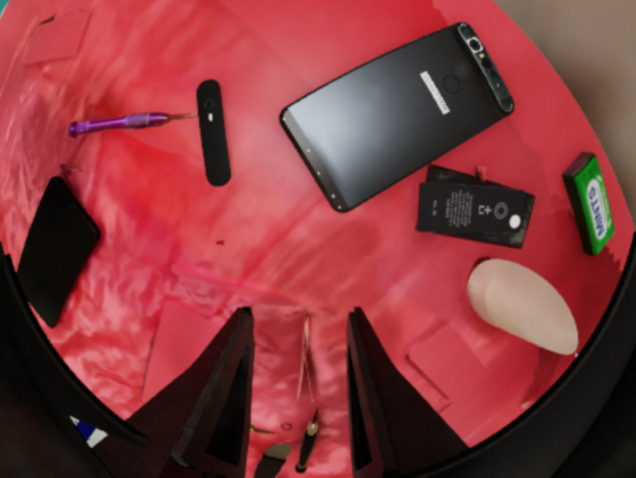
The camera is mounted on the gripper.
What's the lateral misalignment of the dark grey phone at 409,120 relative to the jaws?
Right: 64mm

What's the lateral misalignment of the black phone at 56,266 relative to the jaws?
Left: 233mm

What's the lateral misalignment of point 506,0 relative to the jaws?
Right: 166mm

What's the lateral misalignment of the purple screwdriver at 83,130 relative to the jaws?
Left: 177mm

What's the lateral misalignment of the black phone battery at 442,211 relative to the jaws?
Right: 89mm

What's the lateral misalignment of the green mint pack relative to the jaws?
Right: 230mm

